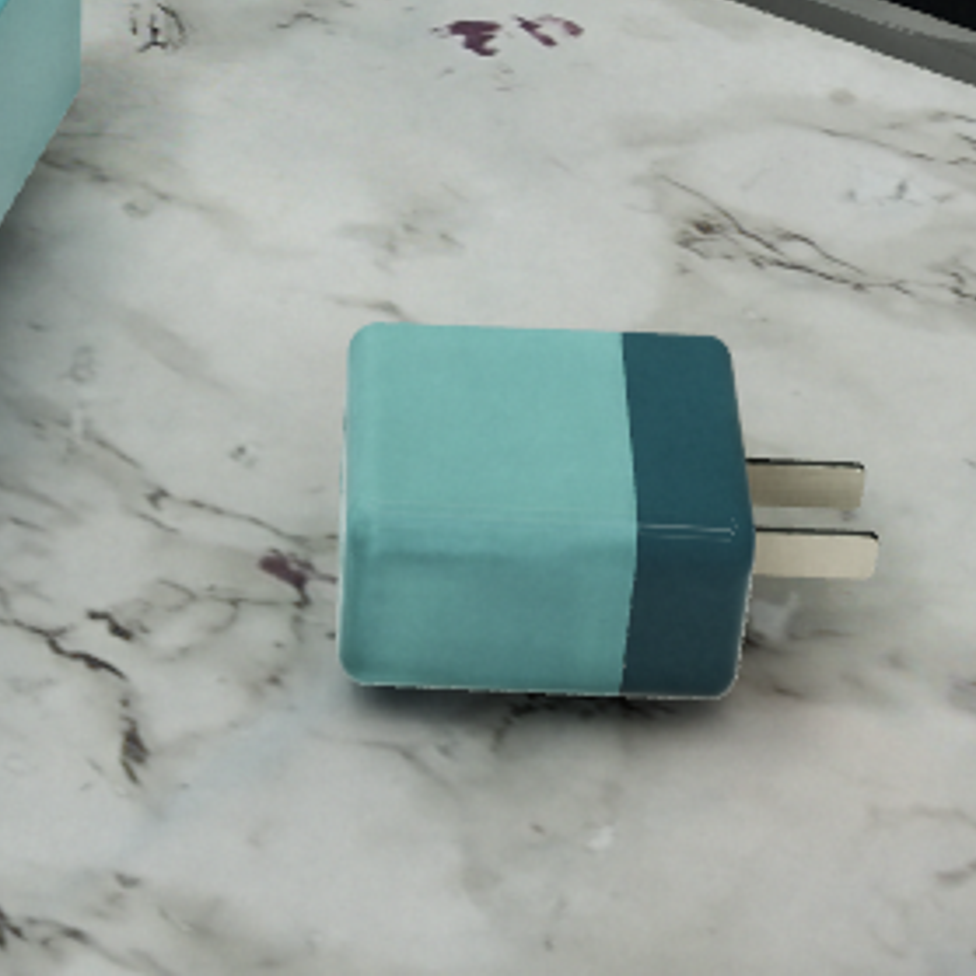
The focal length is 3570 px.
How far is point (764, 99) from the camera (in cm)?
51.8
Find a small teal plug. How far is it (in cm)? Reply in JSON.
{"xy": [501, 529], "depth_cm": 39.3}
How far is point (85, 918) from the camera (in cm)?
37.7
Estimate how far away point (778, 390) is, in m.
0.460
